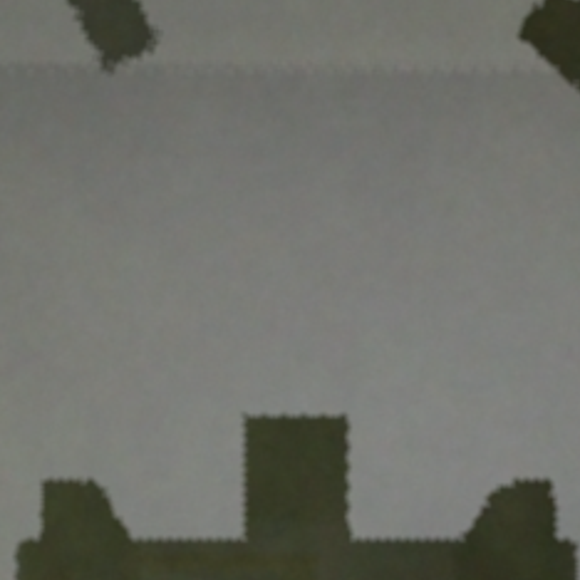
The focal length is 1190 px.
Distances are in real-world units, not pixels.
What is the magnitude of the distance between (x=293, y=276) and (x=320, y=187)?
1.1cm

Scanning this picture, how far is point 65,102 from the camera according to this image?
14.4 cm

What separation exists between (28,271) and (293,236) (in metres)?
0.032

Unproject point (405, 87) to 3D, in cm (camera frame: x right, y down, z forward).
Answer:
(1.4, -2.4, 14.4)

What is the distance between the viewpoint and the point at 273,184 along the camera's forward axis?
143 millimetres

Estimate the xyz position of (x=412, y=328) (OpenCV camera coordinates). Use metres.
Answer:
(0.015, 0.005, 0.142)

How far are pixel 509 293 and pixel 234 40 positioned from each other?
0.146ft

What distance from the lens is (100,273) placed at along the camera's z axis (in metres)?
0.142

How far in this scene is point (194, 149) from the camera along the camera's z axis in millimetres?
143

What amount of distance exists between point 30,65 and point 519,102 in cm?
5.8

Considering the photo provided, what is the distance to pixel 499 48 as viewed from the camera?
144 mm

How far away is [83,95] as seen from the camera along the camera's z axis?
0.144 m

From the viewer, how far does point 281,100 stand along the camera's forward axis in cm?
14.4

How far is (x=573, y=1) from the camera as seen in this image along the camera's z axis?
0.144m

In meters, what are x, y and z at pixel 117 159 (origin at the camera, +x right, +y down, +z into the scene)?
(-0.020, -0.015, 0.143)

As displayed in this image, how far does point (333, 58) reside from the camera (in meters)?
0.144

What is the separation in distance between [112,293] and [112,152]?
0.017m
